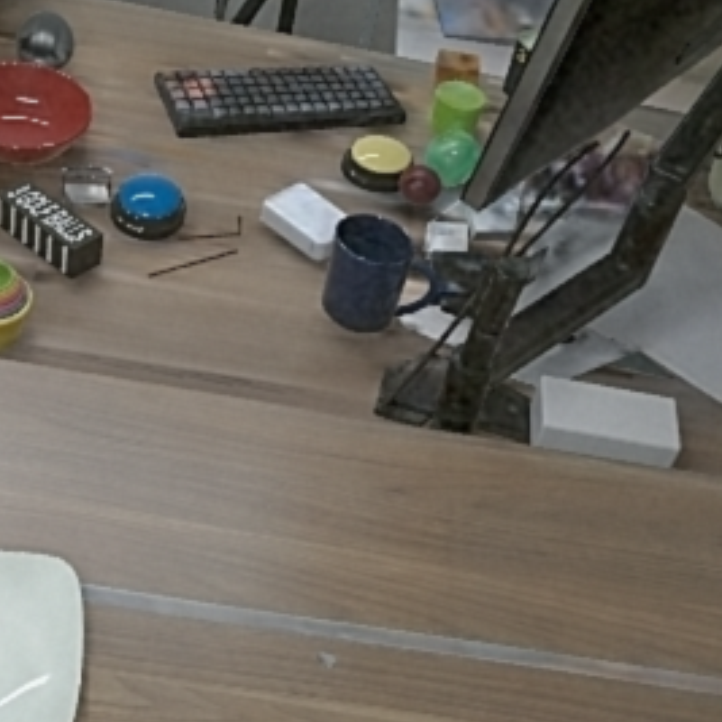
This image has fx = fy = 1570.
1. The keyboard seen at column 279, row 87 or point column 693, row 498: which one is nearer the camera?
point column 693, row 498
2. which of point column 466, row 236 and point column 534, row 85 does the camera see from farther away
point column 466, row 236
3. I'd like to know the distance between the keyboard seen at column 279, row 87 and point column 566, row 574. Answer in m.
0.81
